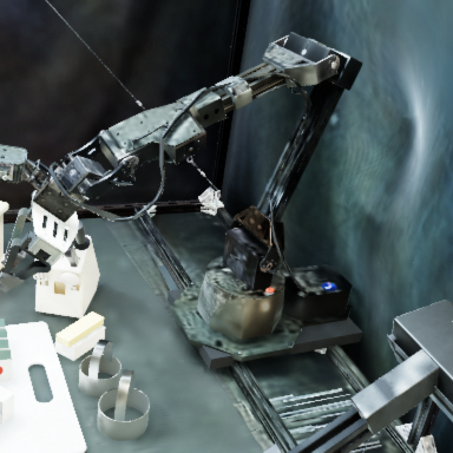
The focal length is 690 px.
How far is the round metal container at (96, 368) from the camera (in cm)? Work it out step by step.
Actual size ≈ 5.6 cm
Opposite edges: (80, 366), (121, 371)
Apparent size = √((121 − 80)² + (371 − 366)²) = 41 px
Depth = focal length × actual size ÷ apparent size = 690 × 5.6 ÷ 41 = 94.2 cm
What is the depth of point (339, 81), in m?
0.934
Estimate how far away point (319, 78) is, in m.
0.906
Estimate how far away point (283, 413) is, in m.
0.974
